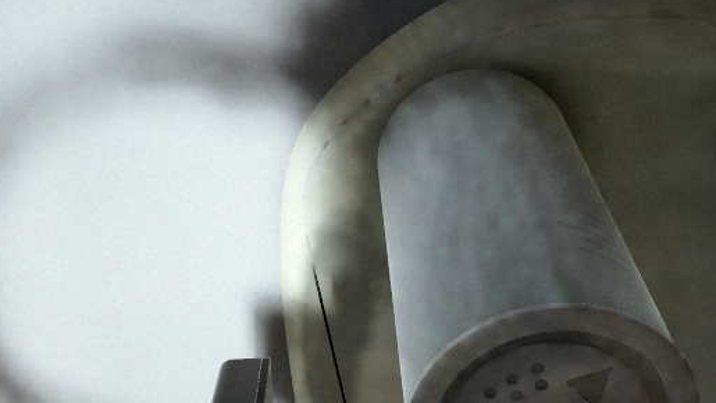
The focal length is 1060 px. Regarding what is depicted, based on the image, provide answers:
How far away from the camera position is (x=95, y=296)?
0.250 m

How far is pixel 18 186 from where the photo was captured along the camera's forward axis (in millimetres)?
235

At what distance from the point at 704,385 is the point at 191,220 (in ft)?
0.427

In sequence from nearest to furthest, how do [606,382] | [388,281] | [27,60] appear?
[606,382], [27,60], [388,281]

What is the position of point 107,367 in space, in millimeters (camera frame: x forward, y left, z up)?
(259, 62, -41)

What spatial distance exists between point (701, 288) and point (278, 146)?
10.3cm

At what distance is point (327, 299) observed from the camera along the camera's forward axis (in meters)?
0.246

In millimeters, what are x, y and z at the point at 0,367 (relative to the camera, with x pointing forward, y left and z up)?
(258, 88, -41)

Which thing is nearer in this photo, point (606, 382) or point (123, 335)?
point (606, 382)

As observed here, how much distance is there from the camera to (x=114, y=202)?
0.238 metres

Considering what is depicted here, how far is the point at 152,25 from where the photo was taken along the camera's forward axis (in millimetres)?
219

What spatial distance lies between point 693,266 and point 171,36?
0.418ft

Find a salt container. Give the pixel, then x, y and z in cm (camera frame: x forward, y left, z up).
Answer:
(530, 288), at (14.8, -2.4, -1.2)

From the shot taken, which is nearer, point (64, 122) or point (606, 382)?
point (606, 382)

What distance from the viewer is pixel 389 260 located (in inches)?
7.49

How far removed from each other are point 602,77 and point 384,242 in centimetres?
5.9

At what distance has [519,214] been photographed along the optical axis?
0.166 metres

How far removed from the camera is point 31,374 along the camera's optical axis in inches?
10.22
